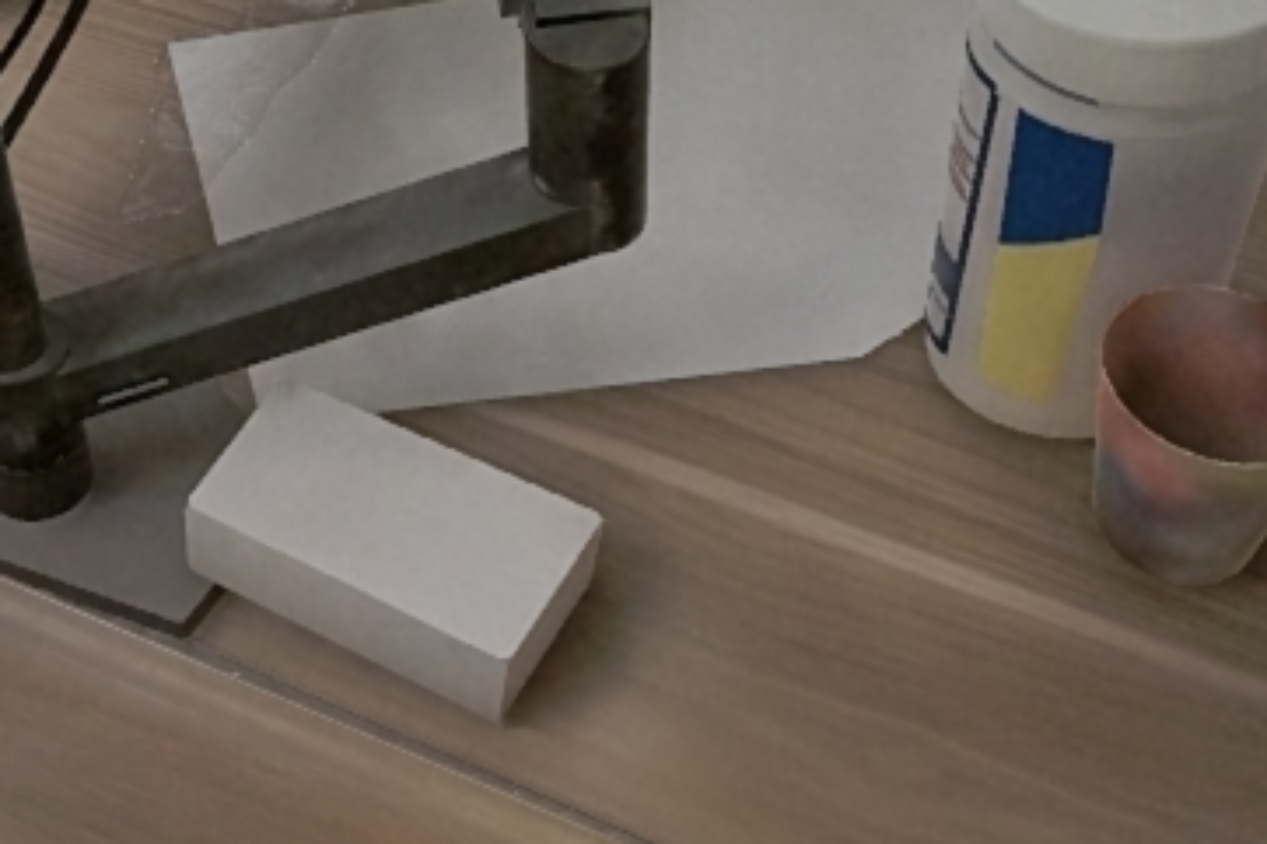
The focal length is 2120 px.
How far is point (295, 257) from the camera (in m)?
0.831
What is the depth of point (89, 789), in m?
0.757
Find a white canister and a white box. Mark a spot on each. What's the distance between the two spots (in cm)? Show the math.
White canister: pixel (1090, 113), depth ≈ 75.1 cm
White box: pixel (505, 576), depth ≈ 80.3 cm
Offset in the image plane ≈ 26.2 cm
Depth offset = 80.3 − 75.1 = 5.2 cm
Straight-line distance = √(offset in the image plane² + depth offset²) = √(26.2² + 5.2²) = 26.7 cm
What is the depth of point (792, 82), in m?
1.033
